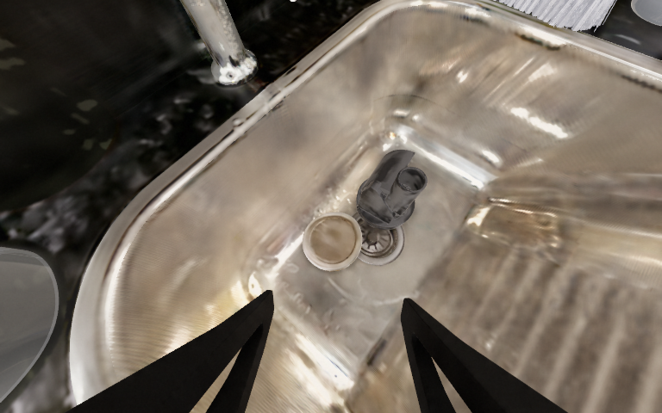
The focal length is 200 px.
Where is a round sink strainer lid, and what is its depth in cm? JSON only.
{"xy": [324, 237], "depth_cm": 32.4}
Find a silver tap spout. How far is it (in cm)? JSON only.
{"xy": [215, 21], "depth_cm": 14.3}
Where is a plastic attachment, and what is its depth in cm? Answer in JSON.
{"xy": [396, 188], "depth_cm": 22.3}
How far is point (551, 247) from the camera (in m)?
0.243
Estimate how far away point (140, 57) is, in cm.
15.9
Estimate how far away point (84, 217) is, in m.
0.141
